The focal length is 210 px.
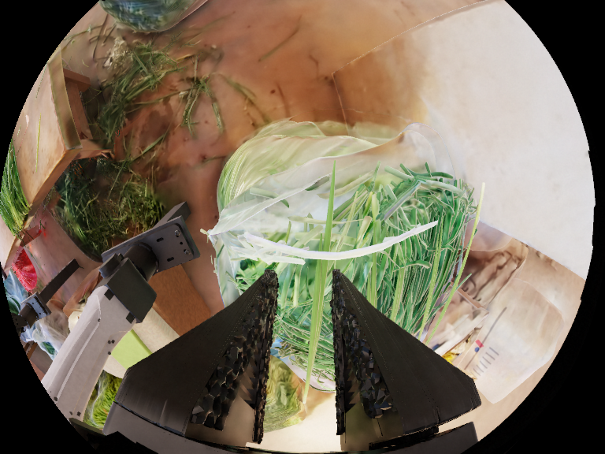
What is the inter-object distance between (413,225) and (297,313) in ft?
0.507

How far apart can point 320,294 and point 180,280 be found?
0.616 m

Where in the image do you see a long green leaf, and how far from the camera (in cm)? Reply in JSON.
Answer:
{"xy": [321, 264], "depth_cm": 15.6}

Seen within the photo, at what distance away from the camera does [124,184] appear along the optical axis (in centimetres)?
49.6

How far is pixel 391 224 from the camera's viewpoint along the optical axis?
0.152 m

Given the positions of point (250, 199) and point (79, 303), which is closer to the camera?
point (250, 199)

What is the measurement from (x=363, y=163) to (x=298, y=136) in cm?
10.9

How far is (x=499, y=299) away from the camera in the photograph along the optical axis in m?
0.535

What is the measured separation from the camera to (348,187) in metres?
0.188

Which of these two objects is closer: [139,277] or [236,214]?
[236,214]

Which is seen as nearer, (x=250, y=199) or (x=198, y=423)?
(x=198, y=423)

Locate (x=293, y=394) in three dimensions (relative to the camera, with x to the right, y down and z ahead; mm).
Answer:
(-45, 833, 812)

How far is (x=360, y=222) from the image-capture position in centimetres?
18.5

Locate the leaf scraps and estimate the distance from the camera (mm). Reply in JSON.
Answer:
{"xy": [86, 187], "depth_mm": 422}

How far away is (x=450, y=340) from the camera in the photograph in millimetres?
459

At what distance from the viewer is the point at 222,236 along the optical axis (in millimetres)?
196

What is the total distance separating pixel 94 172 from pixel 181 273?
1.569 feet

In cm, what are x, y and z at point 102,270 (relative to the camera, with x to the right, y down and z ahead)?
(-25.3, 5.5, 17.6)

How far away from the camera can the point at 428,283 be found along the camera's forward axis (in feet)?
0.805
